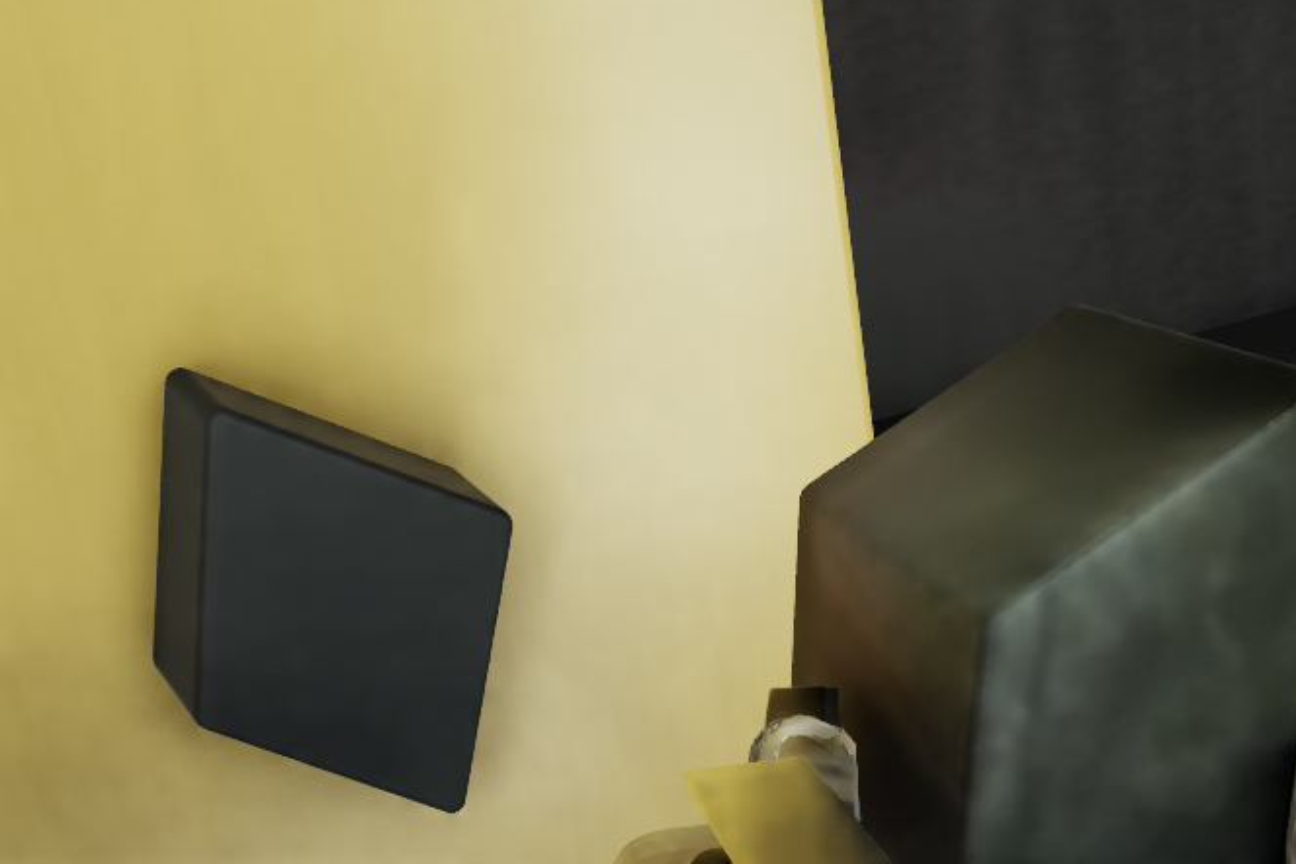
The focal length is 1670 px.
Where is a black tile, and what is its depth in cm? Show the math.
Location: (298, 556)
Endpoints: (158, 536), (490, 650)
Apparent size = sqrt((490 - 158)^2 + (650 - 536)^2) = 351 px
True size ≈ 4.9 cm
Distance from the camera = focal length * true size / apparent size = 1670 * 4.9 / 351 = 23.3 cm
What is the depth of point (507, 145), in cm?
24.2
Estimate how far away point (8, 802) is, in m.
0.236
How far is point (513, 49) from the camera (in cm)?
23.9
